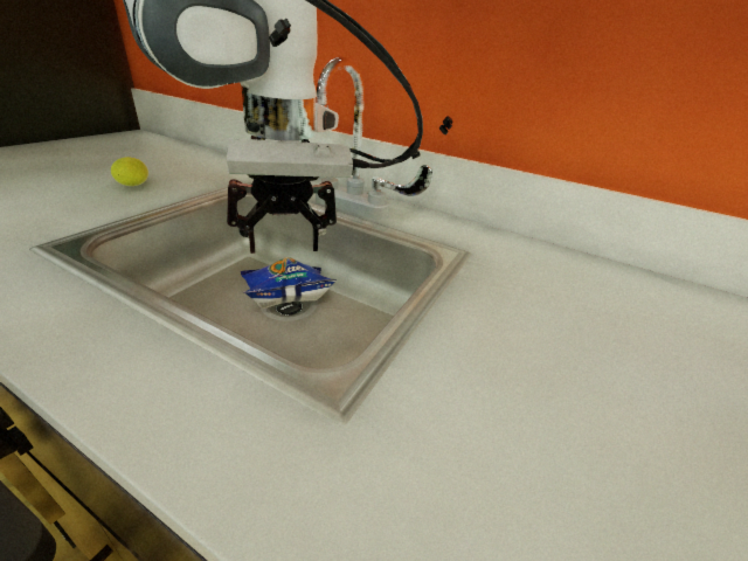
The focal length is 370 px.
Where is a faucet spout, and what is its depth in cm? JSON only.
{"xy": [336, 64], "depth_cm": 51.7}
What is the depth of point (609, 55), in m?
0.497
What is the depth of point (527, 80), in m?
0.554
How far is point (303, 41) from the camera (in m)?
0.392
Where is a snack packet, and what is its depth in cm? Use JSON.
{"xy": [281, 290], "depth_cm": 53.6}
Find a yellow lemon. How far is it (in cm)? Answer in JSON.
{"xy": [136, 171], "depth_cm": 65.1}
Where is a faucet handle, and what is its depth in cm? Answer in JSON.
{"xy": [424, 172], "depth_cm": 57.2}
